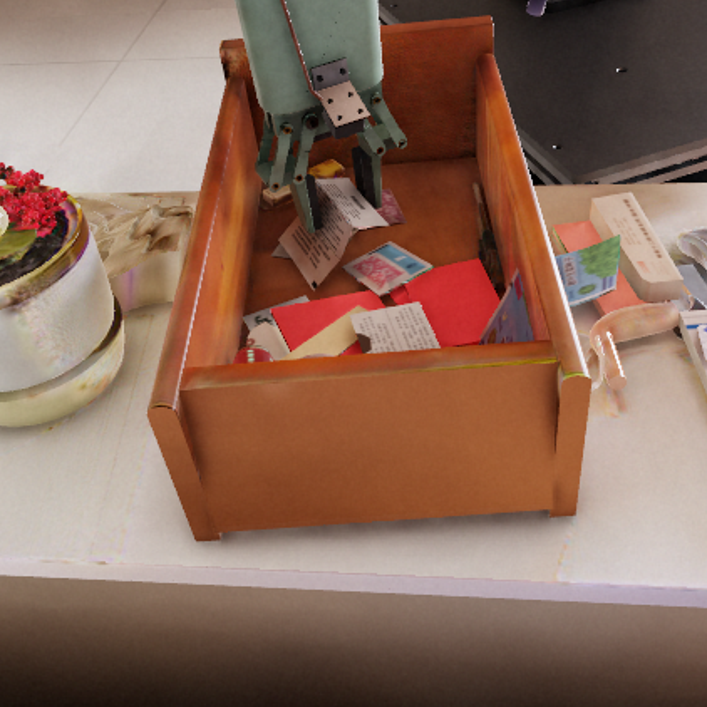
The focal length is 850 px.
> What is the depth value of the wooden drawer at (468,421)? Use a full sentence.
Seen from the camera, the wooden drawer at (468,421) lies at a depth of 0.480 m.
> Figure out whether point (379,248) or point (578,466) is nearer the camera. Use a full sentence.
Between point (578,466) and point (379,248), the one that comes first in depth is point (578,466).
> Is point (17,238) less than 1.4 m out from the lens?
Yes.
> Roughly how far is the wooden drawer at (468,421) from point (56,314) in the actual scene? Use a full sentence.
The wooden drawer at (468,421) and point (56,314) sit about 0.294 m from each other.
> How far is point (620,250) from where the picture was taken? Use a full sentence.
The depth of point (620,250) is 0.679 m.
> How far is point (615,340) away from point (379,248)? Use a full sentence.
The straight-line distance between point (615,340) and point (379,248) is 0.210 m.
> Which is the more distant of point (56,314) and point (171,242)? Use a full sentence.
Depth comparison of point (56,314) and point (171,242): the farther is point (171,242).
